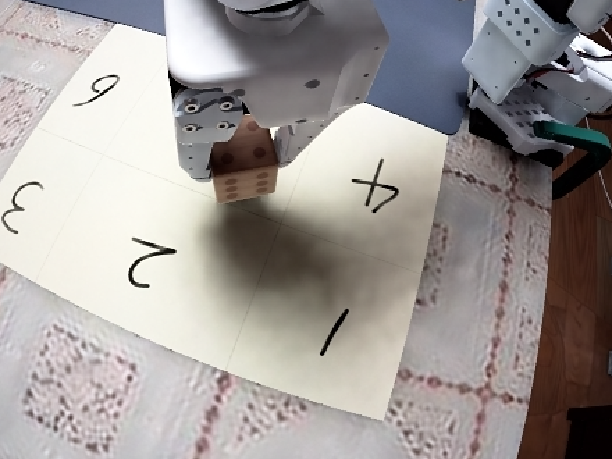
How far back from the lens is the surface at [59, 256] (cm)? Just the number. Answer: 21.1
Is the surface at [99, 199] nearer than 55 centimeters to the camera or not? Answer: Yes.
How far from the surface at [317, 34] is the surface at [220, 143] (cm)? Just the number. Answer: 8.4
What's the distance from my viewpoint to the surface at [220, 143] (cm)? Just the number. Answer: 18.2
